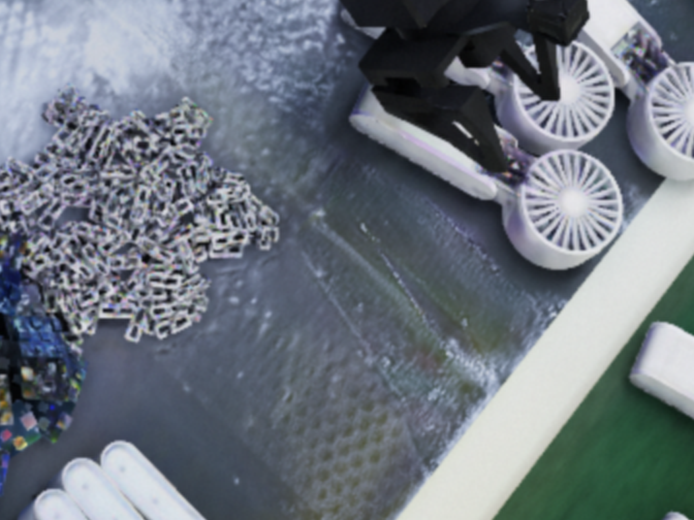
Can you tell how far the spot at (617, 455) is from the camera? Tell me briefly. About 2.08 metres.
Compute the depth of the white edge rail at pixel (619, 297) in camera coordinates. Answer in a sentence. The depth is 2.10 metres.
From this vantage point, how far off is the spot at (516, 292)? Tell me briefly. Approximately 2.07 metres.
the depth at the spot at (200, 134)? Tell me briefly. Looks like 1.99 metres.
